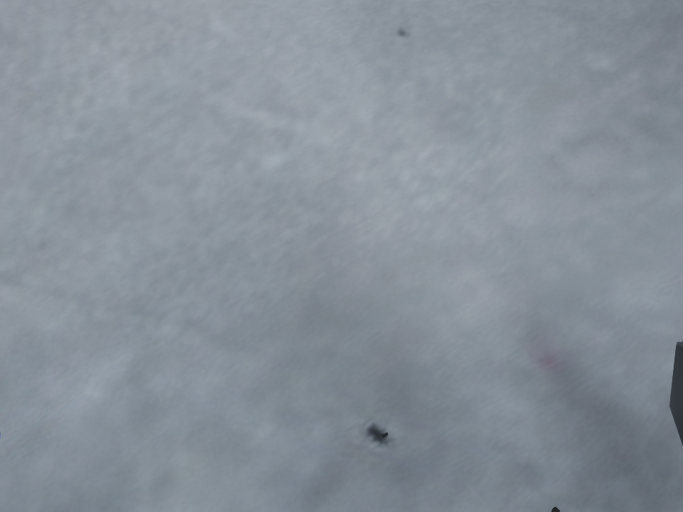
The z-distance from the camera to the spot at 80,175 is 28cm.
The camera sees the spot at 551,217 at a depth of 25cm.
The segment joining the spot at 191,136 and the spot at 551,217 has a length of 10cm.
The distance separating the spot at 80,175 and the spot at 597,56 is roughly 15cm.
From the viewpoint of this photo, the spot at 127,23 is 31cm away.
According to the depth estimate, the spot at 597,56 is 28cm from the camera.
